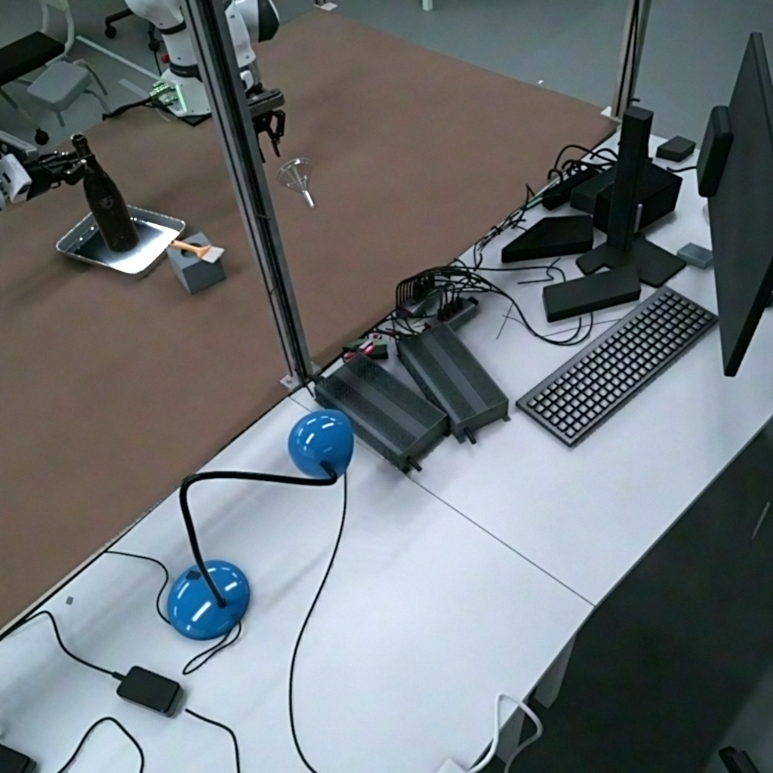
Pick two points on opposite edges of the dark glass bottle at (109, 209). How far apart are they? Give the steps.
True size: about 22.4 cm
Edges: (89, 166), (128, 250)
Size in the image = sqrt((128 - 89)^2 + (250 - 166)^2) = 93 px
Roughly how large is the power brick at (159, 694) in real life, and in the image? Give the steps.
True size: about 9.4 cm
Edges: (123, 679), (179, 703)
Size in the image = sqrt((179 - 123)^2 + (703 - 679)^2) = 61 px
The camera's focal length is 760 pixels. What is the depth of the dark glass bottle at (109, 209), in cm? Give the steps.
Depth = focal length * true size / size in the image = 760 * 22.4 / 93 = 183.1 cm
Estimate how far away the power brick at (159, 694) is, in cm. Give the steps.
Depth = focal length * true size / size in the image = 760 * 9.4 / 61 = 117.1 cm
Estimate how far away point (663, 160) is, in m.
1.923
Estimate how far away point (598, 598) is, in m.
1.220
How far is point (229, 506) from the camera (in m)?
1.380
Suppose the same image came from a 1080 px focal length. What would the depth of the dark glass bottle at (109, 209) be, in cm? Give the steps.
Depth = focal length * true size / size in the image = 1080 * 22.4 / 93 = 260.1 cm
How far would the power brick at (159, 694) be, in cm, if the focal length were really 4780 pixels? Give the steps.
Depth = focal length * true size / size in the image = 4780 * 9.4 / 61 = 736.6 cm
